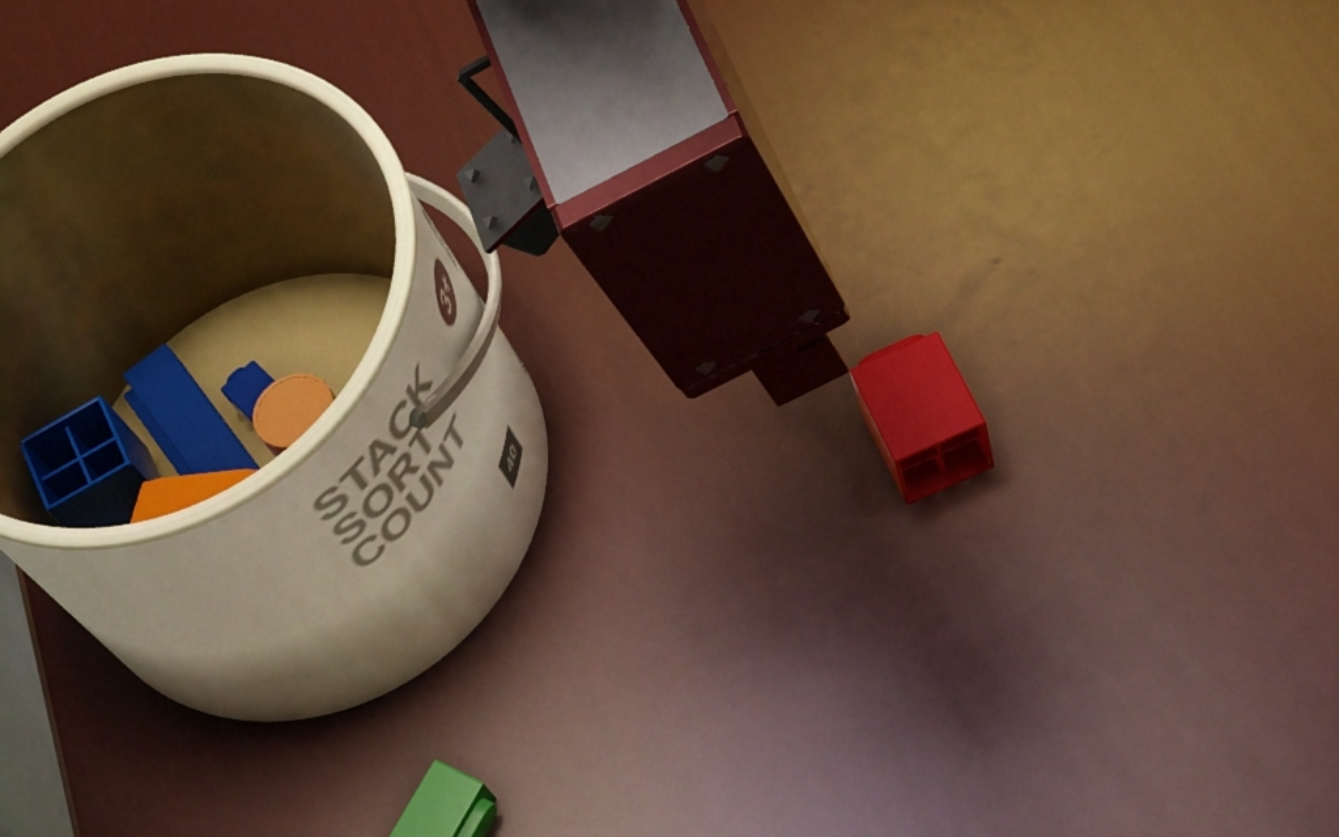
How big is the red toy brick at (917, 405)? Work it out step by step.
Actual size ≈ 5.0 cm
Edges: (888, 345), (956, 483)
Size in pixels = sqrt((956 - 888)^2 + (483 - 345)^2) = 154 px
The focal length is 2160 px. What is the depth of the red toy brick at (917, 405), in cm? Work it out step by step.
Depth = focal length * actual size / size in pixels = 2160 * 5.0 / 154 = 70.1 cm
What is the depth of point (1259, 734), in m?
0.645
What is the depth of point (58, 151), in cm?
69.8
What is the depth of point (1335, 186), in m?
0.730
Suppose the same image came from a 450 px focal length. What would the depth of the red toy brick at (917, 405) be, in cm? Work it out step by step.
Depth = focal length * actual size / size in pixels = 450 * 5.0 / 154 = 14.6 cm
